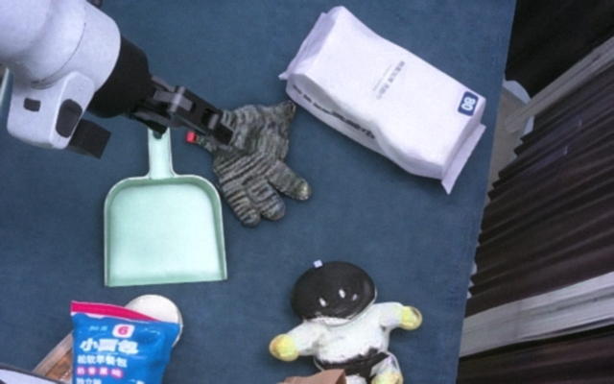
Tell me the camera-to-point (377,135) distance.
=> That's 1.67 metres.
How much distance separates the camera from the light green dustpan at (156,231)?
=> The light green dustpan at (156,231) sits about 1.68 metres away.
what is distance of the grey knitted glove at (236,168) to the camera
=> Estimated at 1.70 metres.
